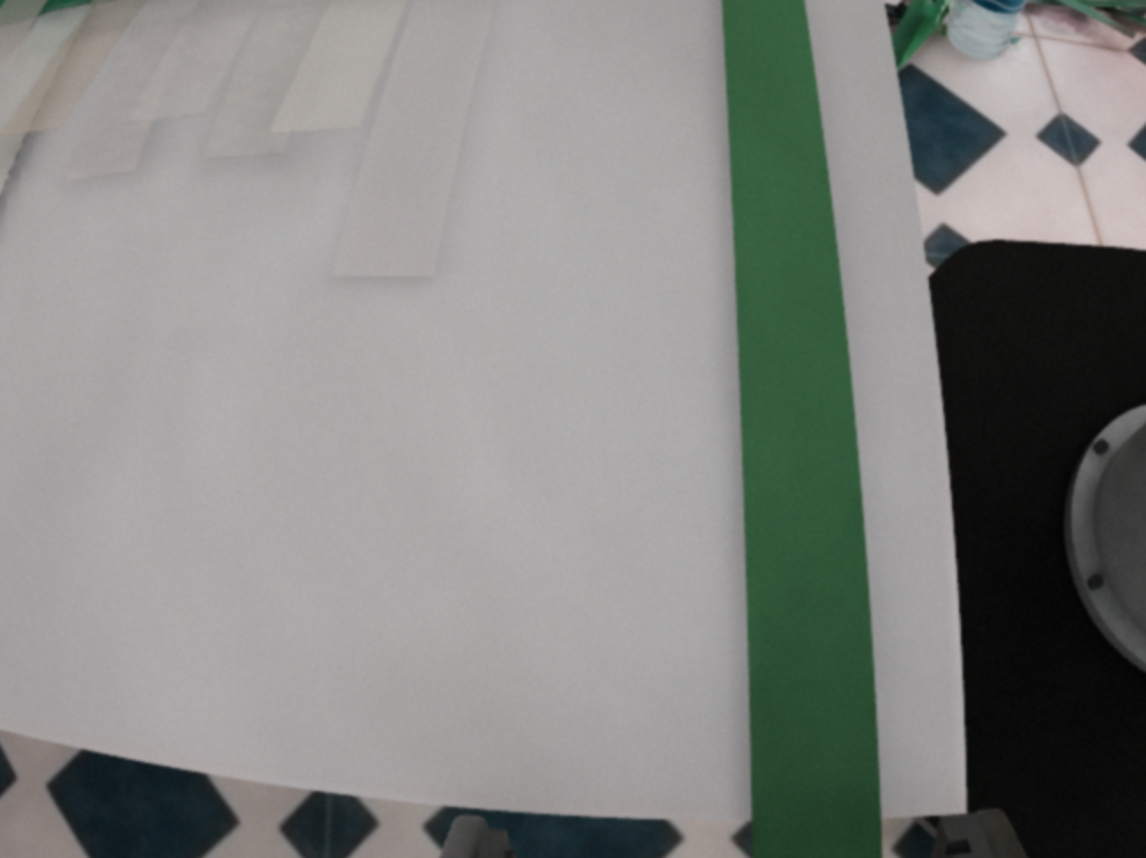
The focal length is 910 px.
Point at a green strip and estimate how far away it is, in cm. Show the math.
Location: (778, 319)
Endpoints: (737, 339), (847, 334)
Span in the image = √((847 - 737)² + (339 - 334)²) = 110 px
True span ≈ 1.8 cm
Distance = focal length · true span / span in the image = 910 · 1.8 / 110 = 14.9 cm
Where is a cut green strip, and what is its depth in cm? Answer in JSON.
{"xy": [921, 7], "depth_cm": 82.8}
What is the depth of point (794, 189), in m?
0.152
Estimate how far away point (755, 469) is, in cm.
13.0
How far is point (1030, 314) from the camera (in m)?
0.653
